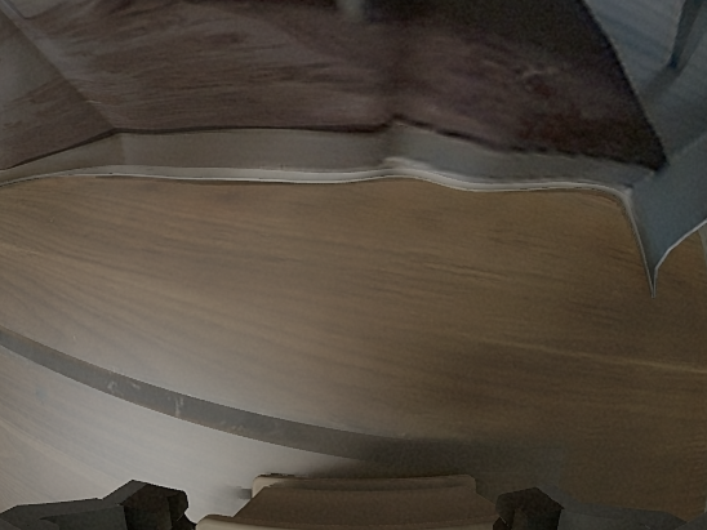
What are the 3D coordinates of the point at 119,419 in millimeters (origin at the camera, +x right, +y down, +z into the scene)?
(-178, 117, 222)

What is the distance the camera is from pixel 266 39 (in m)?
0.167

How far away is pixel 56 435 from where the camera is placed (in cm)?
21.2

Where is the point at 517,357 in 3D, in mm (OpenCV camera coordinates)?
(123, 68, 249)

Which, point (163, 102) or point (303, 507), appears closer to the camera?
point (303, 507)

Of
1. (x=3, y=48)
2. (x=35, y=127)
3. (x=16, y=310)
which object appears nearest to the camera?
(x=3, y=48)

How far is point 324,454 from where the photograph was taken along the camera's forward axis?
0.222 metres

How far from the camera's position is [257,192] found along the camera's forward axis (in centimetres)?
29.4

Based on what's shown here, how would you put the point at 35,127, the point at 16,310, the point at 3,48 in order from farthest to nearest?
1. the point at 16,310
2. the point at 35,127
3. the point at 3,48

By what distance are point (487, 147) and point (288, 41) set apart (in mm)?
163

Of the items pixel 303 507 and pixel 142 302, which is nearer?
pixel 303 507

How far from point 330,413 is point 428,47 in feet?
0.786

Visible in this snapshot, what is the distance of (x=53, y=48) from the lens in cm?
14.2

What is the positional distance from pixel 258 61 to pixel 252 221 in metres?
0.134

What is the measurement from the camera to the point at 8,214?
0.944 ft

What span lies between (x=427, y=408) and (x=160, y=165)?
0.281 meters

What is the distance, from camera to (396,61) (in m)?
0.193

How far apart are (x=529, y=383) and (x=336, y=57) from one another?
25.4 centimetres

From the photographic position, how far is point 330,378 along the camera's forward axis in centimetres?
24.2

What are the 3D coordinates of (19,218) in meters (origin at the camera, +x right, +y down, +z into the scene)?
(-0.368, -0.056, 0.286)

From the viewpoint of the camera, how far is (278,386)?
0.239 m

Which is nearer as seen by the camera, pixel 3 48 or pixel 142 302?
pixel 3 48

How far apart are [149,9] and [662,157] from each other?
380 mm
